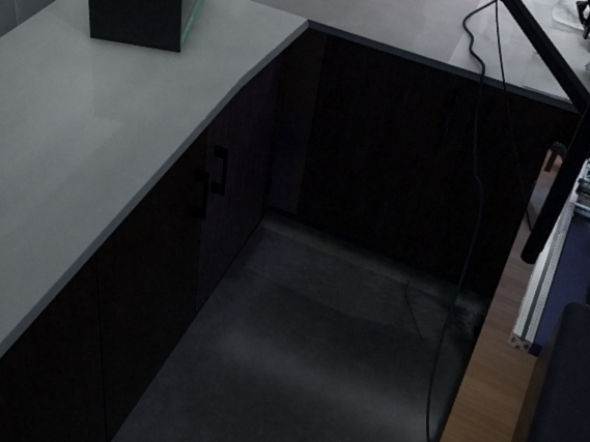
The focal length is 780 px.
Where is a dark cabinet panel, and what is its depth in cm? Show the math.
Location: (386, 160)
Opposite edges: (312, 127), (450, 173)
Size in the image = sqrt((450 - 312)^2 + (173 - 127)^2) = 145 px
True size ≈ 43.5 cm
Distance from the camera = focal length * true size / size in the image = 780 * 43.5 / 145 = 234.0 cm
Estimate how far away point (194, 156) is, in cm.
181.4
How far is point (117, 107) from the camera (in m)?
1.760
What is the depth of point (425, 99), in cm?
216.5
